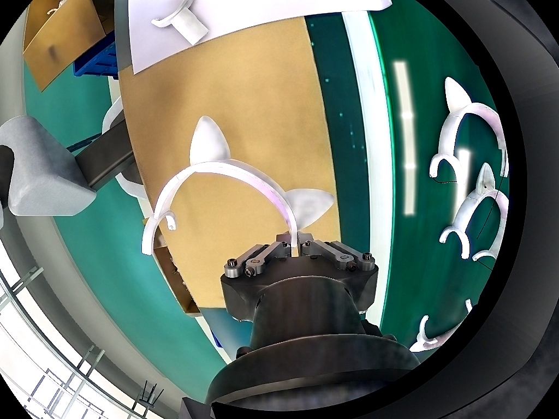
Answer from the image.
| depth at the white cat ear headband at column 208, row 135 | 19cm |
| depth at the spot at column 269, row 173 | 29cm |
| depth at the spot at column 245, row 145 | 28cm |
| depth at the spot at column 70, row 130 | 100cm |
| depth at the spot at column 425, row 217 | 30cm |
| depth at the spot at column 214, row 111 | 26cm |
